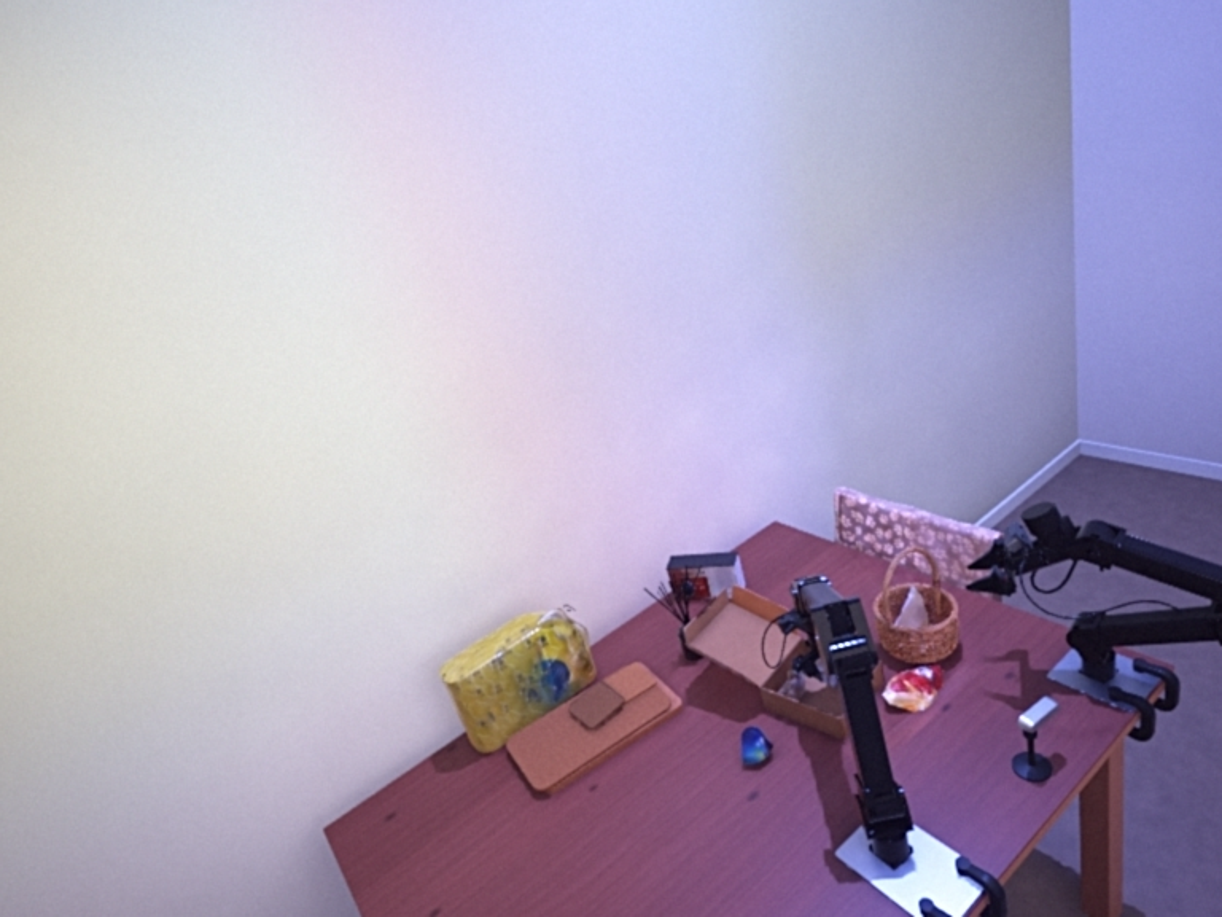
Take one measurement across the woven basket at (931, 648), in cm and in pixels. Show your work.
Actual size ≈ 26.7 cm
Opposite edges: (911, 547), (919, 663)
Size in pixels = √((919 - 911)² + (663 - 547)²) = 116 px
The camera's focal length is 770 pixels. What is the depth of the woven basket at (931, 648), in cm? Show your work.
Distance from the camera = focal length · actual size / size in pixels = 770 · 26.7 / 116 = 177.2 cm
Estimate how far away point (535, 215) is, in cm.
184.1
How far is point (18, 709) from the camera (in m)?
1.450
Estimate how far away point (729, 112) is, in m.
2.102
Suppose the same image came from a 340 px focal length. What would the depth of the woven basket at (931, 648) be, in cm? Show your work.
Distance from the camera = focal length · actual size / size in pixels = 340 · 26.7 / 116 = 78.3 cm
